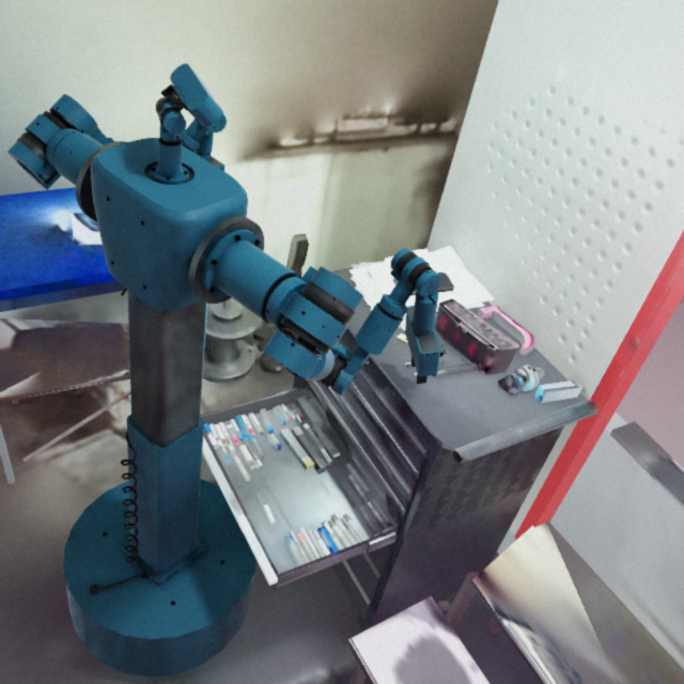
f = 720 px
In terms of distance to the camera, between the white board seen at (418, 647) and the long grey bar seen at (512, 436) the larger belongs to the white board.
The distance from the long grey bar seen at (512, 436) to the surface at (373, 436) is 41 cm.
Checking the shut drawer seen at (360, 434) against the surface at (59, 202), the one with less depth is the shut drawer seen at (360, 434).
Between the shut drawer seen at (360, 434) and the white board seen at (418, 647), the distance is 63 cm.
